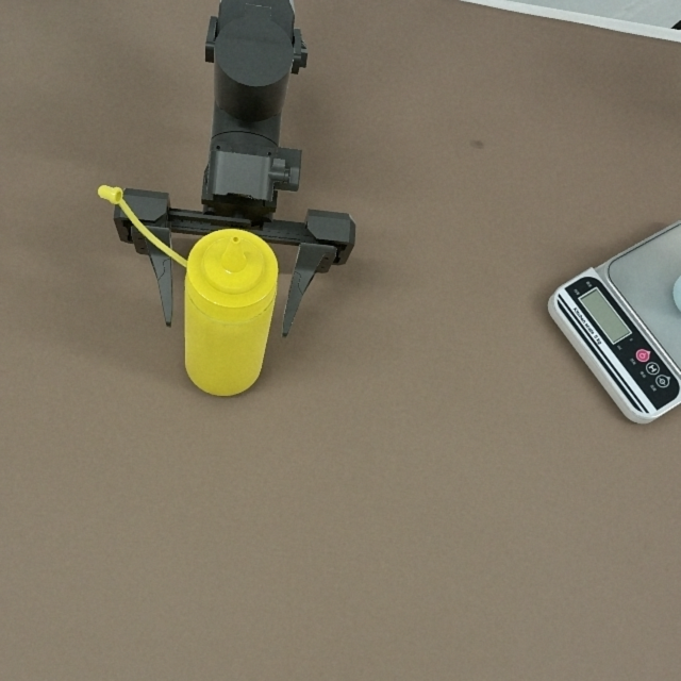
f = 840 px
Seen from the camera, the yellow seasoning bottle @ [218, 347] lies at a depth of 0.62 m.
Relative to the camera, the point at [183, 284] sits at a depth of 0.75 m.
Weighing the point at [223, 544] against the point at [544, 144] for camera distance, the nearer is the point at [223, 544].
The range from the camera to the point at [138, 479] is 0.67 m.
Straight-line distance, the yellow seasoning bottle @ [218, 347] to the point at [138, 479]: 0.14 m.
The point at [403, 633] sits 0.65 m from the camera.
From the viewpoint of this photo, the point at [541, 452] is 0.74 m away.
